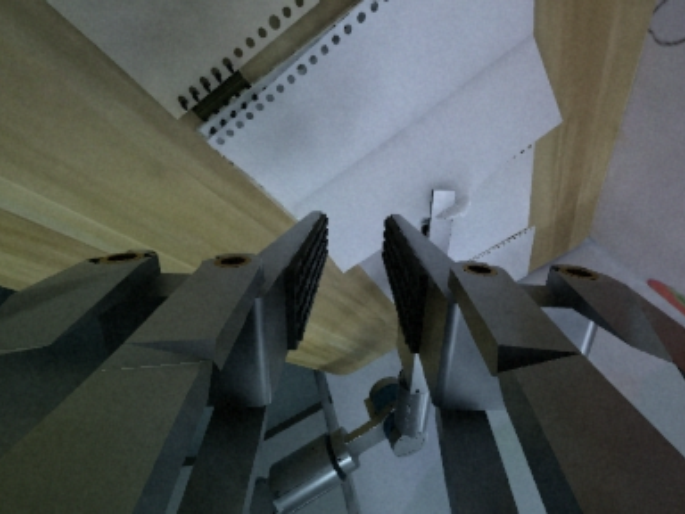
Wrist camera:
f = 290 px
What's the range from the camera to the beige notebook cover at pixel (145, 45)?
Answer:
17.8cm
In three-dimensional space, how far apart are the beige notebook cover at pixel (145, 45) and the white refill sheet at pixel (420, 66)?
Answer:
17.7cm
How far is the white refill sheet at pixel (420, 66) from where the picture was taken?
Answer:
21.8cm
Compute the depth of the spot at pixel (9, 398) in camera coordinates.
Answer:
29.8cm
